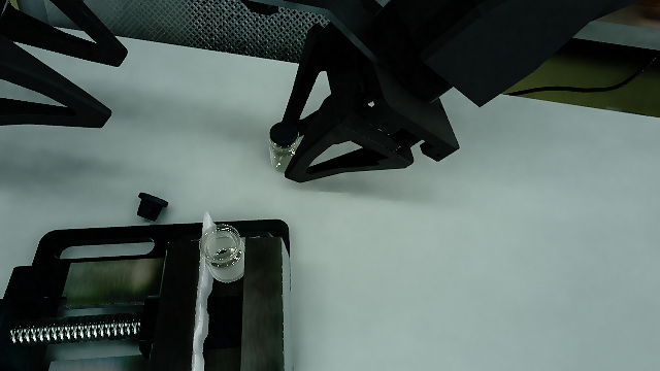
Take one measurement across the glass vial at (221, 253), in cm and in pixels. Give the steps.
Real span ≈ 2.1 cm
Edges: (205, 262), (243, 243)
Apparent span = √((243 - 205)² + (262 - 243)²) = 42 px
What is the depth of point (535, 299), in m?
0.251
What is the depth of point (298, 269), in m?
0.255
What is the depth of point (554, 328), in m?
0.242
